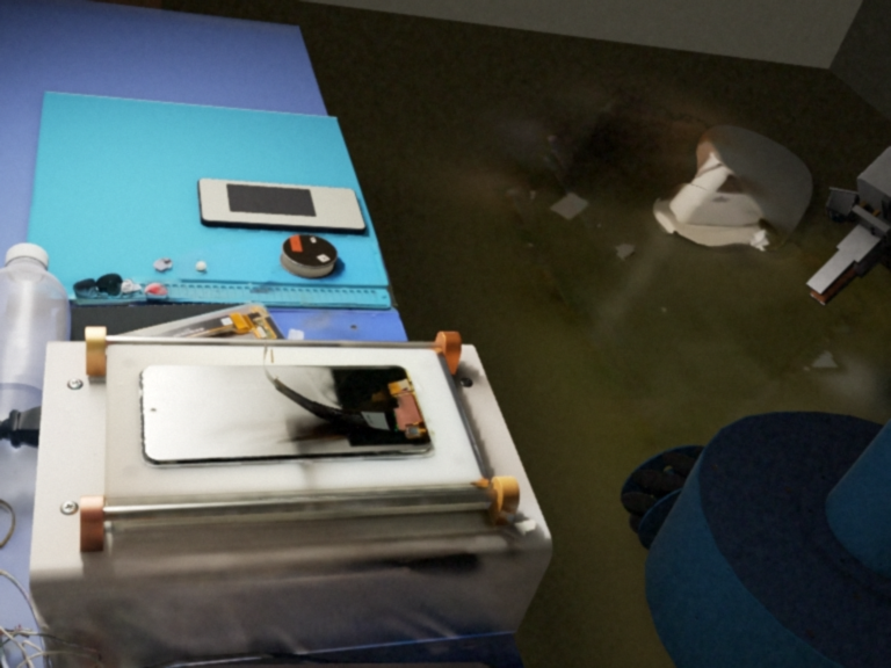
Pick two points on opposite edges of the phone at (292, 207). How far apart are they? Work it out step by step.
True span ≈ 15.1 cm
Endpoints: (198, 202), (361, 211)
Apparent span = √((361 − 198)² + (211 − 202)²) = 163 px
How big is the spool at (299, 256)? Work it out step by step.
True span ≈ 5.1 cm
Endpoints: (279, 256), (337, 256)
Apparent span = 337 − 279 = 58 px
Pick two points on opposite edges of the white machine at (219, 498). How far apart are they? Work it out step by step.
True span ≈ 27.4 cm
Endpoints: (34, 496), (536, 503)
Apparent span = √((536 − 34)² + (503 − 496)²) = 502 px
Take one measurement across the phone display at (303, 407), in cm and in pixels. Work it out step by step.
True span ≈ 15.7 cm
Endpoints: (143, 413), (419, 403)
Apparent span = √((419 − 143)² + (413 − 403)²) = 276 px
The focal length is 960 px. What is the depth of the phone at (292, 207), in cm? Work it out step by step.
Distance = focal length × true span ÷ apparent span = 960 × 15.1 ÷ 163 = 88.9 cm
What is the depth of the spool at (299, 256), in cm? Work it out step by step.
Distance = focal length × true span ÷ apparent span = 960 × 5.1 ÷ 58 = 84.4 cm
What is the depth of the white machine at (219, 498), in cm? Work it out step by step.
Distance = focal length × true span ÷ apparent span = 960 × 27.4 ÷ 502 = 52.4 cm
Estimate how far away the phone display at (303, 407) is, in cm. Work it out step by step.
Distance = focal length × true span ÷ apparent span = 960 × 15.7 ÷ 276 = 54.6 cm
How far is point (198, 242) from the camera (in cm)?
83.2
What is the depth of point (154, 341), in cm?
56.9
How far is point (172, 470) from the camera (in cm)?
49.5
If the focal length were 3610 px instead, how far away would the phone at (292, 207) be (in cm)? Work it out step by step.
Distance = focal length × true span ÷ apparent span = 3610 × 15.1 ÷ 163 = 334.4 cm
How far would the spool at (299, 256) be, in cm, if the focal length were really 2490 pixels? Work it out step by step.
Distance = focal length × true span ÷ apparent span = 2490 × 5.1 ÷ 58 = 218.9 cm
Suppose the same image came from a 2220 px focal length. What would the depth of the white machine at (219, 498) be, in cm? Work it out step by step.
Distance = focal length × true span ÷ apparent span = 2220 × 27.4 ÷ 502 = 121.2 cm
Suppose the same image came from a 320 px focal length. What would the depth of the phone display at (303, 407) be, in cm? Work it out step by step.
Distance = focal length × true span ÷ apparent span = 320 × 15.7 ÷ 276 = 18.2 cm
